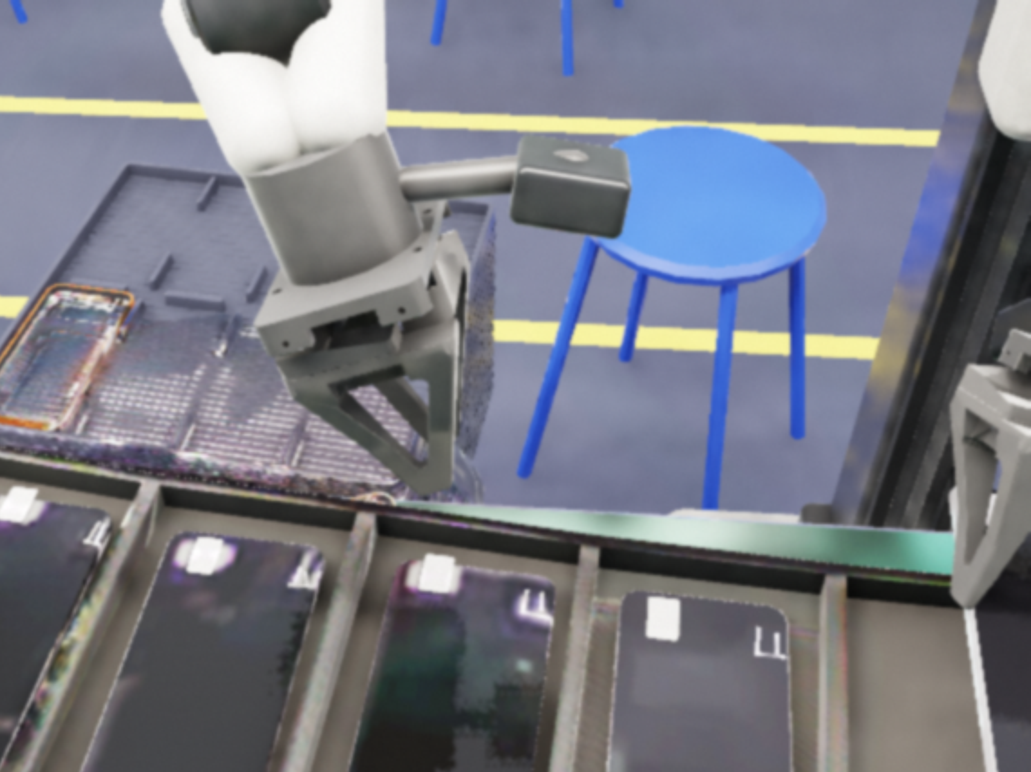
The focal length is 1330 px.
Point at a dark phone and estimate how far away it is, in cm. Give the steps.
Location: (462, 760)
Edge pixels: (363, 701), (538, 724)
Size in pixels = √((538 − 363)² + (724 − 701)²) = 177 px
Physical size ≈ 7.4 cm
Depth = focal length × physical size / size in pixels = 1330 × 7.4 / 177 = 55.6 cm
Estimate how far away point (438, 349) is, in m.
0.486
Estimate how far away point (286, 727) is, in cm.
56.1
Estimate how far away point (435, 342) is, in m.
0.487
